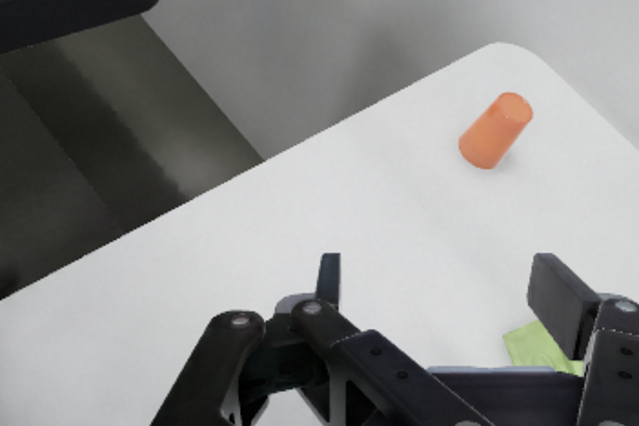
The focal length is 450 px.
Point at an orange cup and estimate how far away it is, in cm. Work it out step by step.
Pixel: (496, 119)
Edge pixels: (479, 114), (513, 144)
Size in pixels = √((513 − 479)² + (144 − 114)²) = 45 px
Actual size ≈ 3.5 cm
Distance from the camera = focal length × actual size / size in pixels = 450 × 3.5 / 45 = 35.0 cm
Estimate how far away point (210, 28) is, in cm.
95.7
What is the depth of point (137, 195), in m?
0.976
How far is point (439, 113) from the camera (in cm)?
39.1
